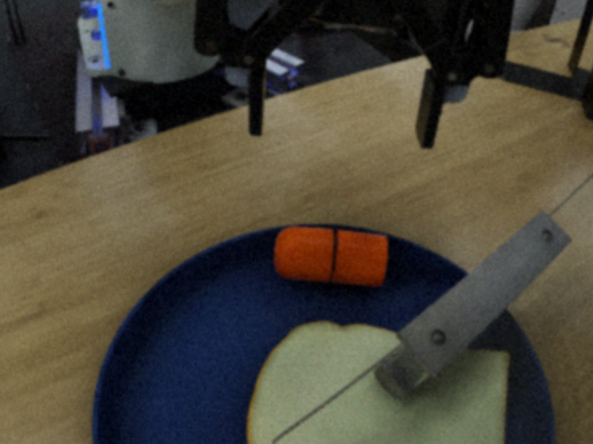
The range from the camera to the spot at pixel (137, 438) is 0.264 metres.
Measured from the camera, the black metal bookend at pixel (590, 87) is 0.506 metres away.
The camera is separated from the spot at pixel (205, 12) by 0.232 metres.
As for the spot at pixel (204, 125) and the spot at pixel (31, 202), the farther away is the spot at pixel (204, 125).
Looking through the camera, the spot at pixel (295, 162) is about 0.428 metres away.
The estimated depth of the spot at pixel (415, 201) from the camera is 0.407 metres.
